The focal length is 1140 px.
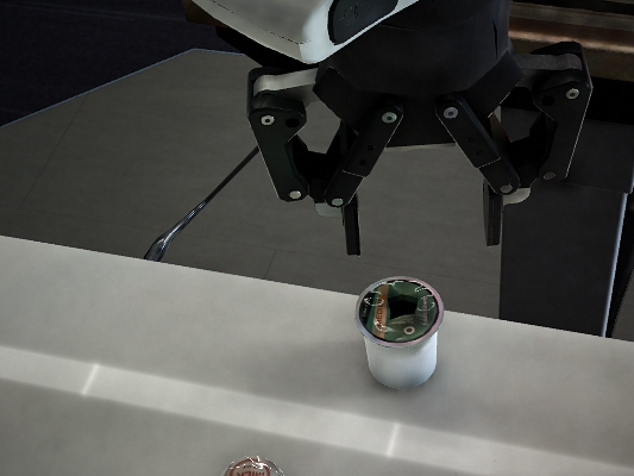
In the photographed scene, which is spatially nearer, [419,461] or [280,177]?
[280,177]

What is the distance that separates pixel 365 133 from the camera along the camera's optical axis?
0.470 meters

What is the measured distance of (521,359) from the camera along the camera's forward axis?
0.621 metres

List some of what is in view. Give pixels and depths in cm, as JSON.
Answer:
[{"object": "coffee pod", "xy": [388, 321], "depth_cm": 59.1}]

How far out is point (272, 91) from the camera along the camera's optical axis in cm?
46.9

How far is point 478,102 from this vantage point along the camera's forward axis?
0.466 meters

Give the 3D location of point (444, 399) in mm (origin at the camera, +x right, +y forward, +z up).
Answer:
(68, 610, -86)

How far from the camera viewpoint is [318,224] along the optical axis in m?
1.858

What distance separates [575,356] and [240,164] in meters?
0.974

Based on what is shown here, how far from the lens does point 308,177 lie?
19.81 inches

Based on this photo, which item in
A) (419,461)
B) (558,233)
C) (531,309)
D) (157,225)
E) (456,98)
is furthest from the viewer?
(157,225)

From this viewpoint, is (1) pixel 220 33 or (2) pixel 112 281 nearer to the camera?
(2) pixel 112 281

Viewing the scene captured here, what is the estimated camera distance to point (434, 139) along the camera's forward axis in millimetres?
483

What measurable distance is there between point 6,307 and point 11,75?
1594 millimetres

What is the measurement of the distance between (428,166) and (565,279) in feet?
2.959

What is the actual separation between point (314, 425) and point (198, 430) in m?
0.063

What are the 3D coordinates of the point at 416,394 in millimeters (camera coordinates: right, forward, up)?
(54, 613, -84)

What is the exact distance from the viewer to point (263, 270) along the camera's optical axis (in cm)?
180.4
